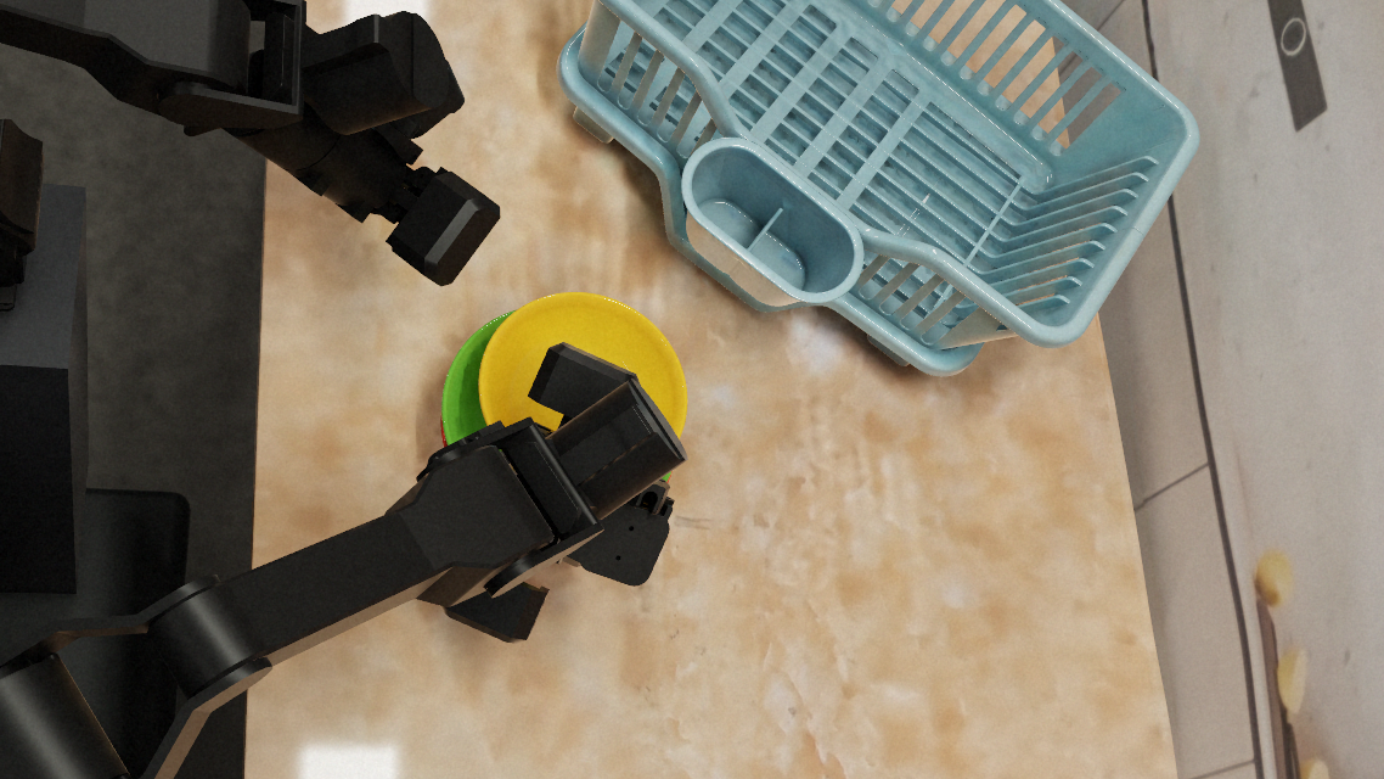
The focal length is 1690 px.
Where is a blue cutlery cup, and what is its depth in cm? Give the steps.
Pixel: (749, 257)
Endpoints: (686, 164), (846, 293)
Span in pixels = √((846 - 686)² + (293 - 164)²) = 206 px
Actual span ≈ 14.7 cm
Depth = focal length · actual span / span in pixels = 1690 · 14.7 / 206 = 120.6 cm
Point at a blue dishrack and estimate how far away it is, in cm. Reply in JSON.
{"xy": [878, 101], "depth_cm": 141.8}
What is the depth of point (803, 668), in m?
1.253
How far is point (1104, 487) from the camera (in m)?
1.409
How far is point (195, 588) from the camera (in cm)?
73.7
